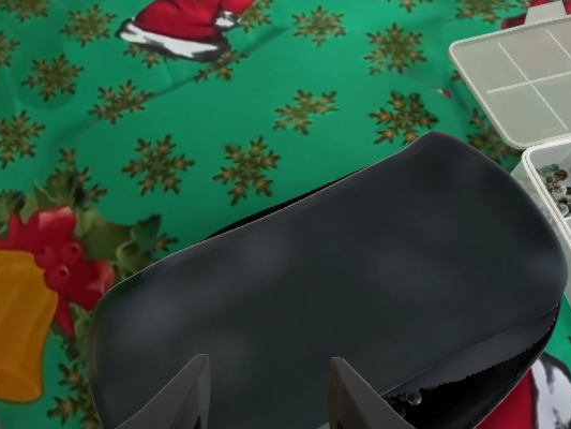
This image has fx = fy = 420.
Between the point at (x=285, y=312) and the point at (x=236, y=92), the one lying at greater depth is the point at (x=236, y=92).
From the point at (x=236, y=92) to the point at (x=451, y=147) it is 154 mm.
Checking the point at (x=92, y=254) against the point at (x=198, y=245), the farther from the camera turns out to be the point at (x=92, y=254).
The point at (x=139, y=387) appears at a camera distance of 166 mm.
